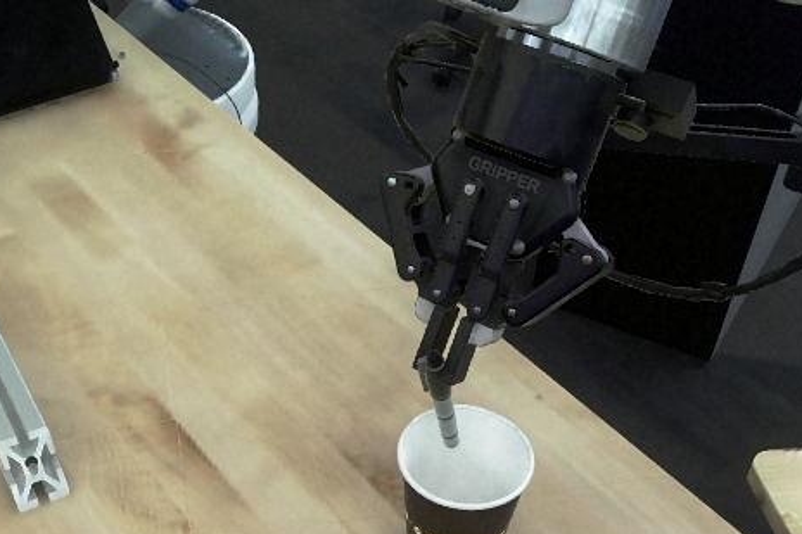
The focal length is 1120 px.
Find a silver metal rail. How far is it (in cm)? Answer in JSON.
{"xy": [18, 427], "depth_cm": 82.3}
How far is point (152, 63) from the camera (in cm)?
128.8
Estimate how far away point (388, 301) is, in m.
0.99
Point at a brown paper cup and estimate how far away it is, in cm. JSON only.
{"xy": [457, 481], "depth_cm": 78.5}
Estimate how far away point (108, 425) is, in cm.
86.3
